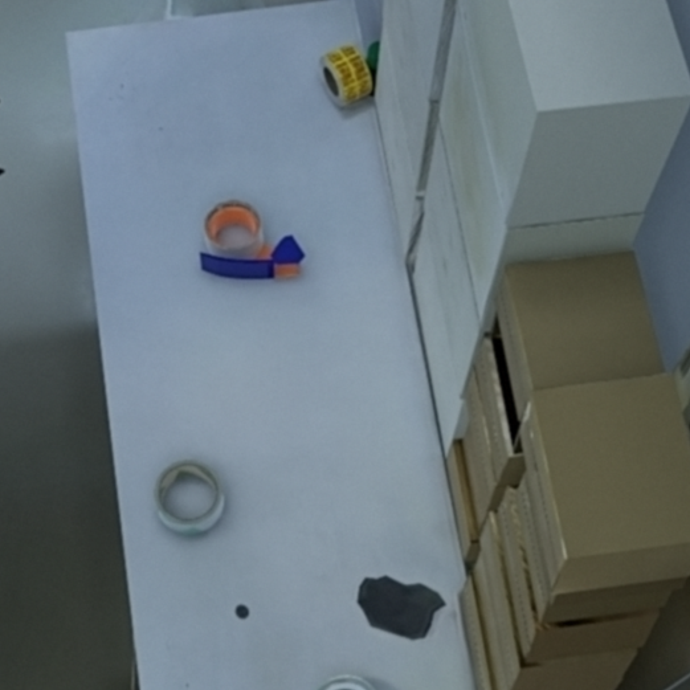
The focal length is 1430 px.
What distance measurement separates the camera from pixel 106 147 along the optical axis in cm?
216.2

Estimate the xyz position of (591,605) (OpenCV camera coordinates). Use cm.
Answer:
(25.5, 27.0, 146.3)

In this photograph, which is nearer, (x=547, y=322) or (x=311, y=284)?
(x=547, y=322)

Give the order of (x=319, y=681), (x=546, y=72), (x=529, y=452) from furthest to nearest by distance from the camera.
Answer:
(x=319, y=681) > (x=529, y=452) > (x=546, y=72)

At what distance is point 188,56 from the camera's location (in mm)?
2231

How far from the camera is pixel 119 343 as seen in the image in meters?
2.037

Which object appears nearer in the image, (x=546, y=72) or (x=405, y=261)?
(x=546, y=72)

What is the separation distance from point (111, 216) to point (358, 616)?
69.6 centimetres

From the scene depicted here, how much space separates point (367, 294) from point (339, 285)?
4.3cm

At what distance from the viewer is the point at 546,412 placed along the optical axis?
1.305 m

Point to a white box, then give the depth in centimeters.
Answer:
(562,45), 127.2 centimeters

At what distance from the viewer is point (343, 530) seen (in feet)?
6.364

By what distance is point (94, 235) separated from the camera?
2.103 m

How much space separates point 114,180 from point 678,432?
1.107 meters

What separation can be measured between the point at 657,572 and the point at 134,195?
1104 mm

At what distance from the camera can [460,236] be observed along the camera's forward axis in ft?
5.467

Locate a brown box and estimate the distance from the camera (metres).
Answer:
(596, 506), 1.268 metres

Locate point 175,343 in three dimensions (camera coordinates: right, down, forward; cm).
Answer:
(-24.1, -0.1, 204.0)

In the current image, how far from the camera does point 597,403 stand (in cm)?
131.0
